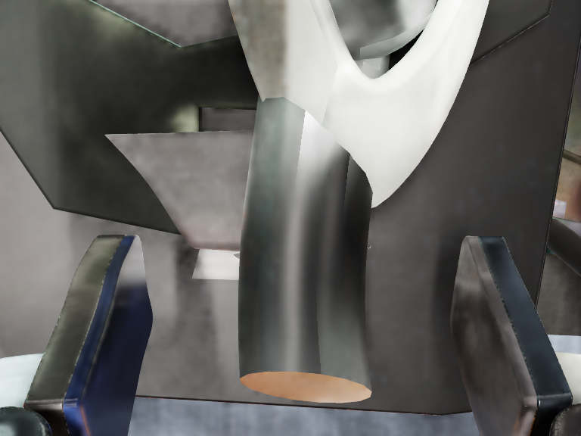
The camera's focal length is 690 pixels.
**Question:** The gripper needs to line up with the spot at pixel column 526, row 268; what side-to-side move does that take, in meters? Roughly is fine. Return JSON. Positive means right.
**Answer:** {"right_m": 0.06}

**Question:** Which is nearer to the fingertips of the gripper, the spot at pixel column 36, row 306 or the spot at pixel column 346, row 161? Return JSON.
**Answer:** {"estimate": "spot at pixel column 346, row 161"}

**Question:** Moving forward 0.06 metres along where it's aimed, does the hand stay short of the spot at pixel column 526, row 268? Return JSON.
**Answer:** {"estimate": false}

